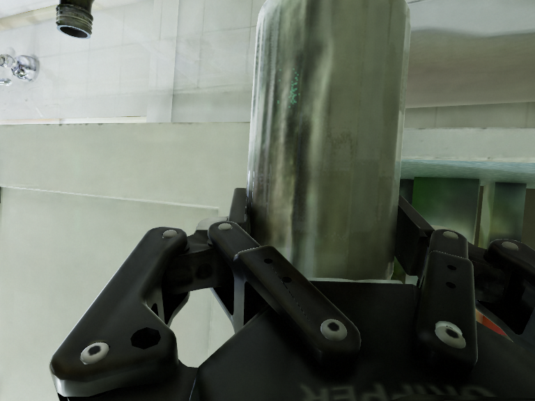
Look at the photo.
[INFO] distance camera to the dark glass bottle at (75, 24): 35.0 cm
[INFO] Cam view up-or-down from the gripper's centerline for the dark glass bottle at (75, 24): up
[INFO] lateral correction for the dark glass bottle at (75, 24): left
